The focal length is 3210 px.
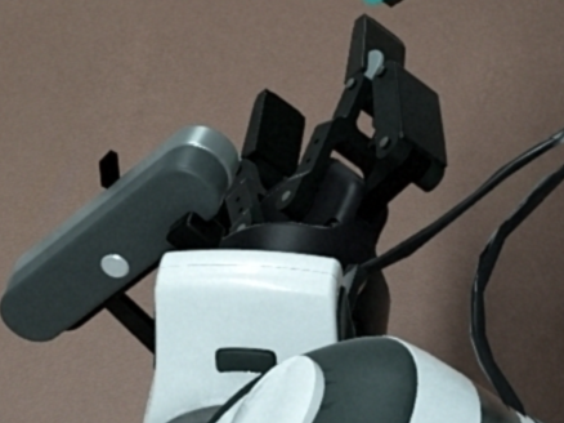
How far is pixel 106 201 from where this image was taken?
1153mm

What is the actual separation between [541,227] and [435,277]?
67 mm

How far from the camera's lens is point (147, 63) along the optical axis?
182.5 cm

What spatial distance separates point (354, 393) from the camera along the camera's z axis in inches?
39.93

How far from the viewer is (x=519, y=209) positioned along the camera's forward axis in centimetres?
103.2

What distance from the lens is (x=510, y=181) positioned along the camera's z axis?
174.4cm

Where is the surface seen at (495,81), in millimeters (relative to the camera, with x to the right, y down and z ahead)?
(119, -72, 1799)

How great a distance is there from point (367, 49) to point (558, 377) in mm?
420

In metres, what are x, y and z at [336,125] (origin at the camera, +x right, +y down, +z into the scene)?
(0.021, -0.033, 1.235)

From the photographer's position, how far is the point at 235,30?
72.46 inches

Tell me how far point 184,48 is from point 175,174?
71.6cm

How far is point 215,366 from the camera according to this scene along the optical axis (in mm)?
1116

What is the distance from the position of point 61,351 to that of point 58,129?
16.6 cm

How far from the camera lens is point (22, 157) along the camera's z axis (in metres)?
1.777

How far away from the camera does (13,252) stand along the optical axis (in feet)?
5.667

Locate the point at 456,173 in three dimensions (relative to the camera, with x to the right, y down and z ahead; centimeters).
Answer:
(9.5, -2.1, 175.0)
